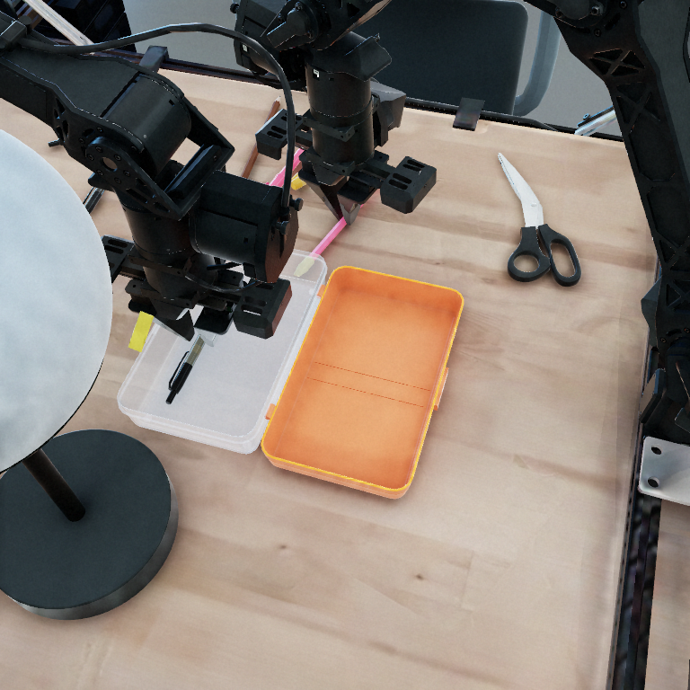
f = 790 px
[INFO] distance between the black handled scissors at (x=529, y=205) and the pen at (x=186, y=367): 392 mm.
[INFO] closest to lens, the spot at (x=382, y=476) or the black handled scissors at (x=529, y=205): The spot at (x=382, y=476).
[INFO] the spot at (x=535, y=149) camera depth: 887 mm.
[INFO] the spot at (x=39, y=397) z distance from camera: 367 mm.
